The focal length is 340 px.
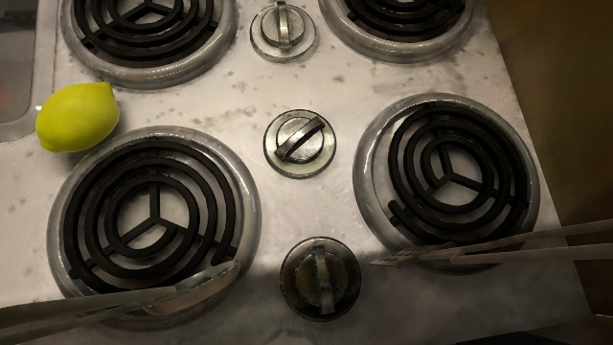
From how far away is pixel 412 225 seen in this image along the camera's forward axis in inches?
8.61

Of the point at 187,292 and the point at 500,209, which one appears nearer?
the point at 187,292

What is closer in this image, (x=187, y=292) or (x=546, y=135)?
(x=187, y=292)

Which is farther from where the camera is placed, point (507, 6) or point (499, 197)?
point (507, 6)

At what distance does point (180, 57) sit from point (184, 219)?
0.404 ft

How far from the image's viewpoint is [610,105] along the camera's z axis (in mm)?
199

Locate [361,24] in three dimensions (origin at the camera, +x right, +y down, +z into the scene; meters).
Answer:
(0.045, -0.120, 0.274)

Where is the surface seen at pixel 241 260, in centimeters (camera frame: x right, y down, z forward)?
(-4.1, 5.5, 21.2)

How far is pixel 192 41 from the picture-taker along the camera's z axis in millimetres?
250

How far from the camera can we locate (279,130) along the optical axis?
9.35 inches

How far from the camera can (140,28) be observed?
247mm

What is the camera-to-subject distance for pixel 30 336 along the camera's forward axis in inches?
2.43

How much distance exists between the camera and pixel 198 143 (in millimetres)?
231

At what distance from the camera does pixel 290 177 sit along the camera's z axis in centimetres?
23.9

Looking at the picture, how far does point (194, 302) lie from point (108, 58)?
0.21 m

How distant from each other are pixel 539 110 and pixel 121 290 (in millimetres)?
308

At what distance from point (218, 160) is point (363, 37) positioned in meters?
0.15

